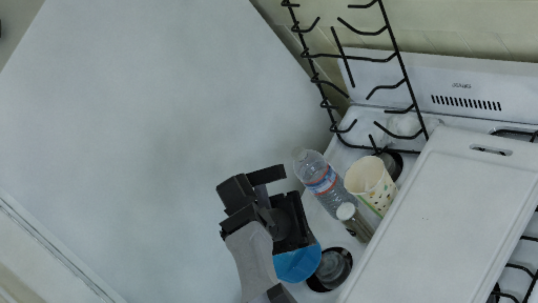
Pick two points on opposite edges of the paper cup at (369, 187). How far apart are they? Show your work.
Actual span ≈ 7.9 cm
Opposite edges: (359, 200), (385, 169)
Span in pixels = √((385 - 359)² + (200 - 169)²) = 40 px
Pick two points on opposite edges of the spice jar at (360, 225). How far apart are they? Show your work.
Actual span ≈ 4.2 cm
Opposite edges: (351, 234), (367, 220)
Span in pixels = √((367 - 351)² + (234 - 220)²) = 21 px
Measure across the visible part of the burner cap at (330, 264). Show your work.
Actual span ≈ 6.0 cm
Opposite edges: (324, 280), (336, 252)
Span in pixels = √((336 - 324)² + (280 - 252)²) = 30 px
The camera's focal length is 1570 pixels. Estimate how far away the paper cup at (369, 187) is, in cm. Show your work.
Depth = focal length × actual span / span in pixels = 1570 × 7.9 / 40 = 310.1 cm
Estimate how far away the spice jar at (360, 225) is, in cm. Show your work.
Depth = focal length × actual span / span in pixels = 1570 × 4.2 / 21 = 314.0 cm
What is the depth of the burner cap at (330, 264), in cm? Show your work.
Depth = focal length × actual span / span in pixels = 1570 × 6.0 / 30 = 314.0 cm
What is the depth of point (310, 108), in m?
3.20
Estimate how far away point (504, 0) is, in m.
2.73
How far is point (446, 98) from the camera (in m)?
3.01
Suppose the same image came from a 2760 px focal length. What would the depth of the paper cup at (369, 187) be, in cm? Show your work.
Depth = focal length × actual span / span in pixels = 2760 × 7.9 / 40 = 545.1 cm
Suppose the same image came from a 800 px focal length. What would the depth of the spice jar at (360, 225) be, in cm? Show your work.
Depth = focal length × actual span / span in pixels = 800 × 4.2 / 21 = 160.0 cm
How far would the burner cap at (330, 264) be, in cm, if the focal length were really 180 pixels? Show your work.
Depth = focal length × actual span / span in pixels = 180 × 6.0 / 30 = 36.0 cm
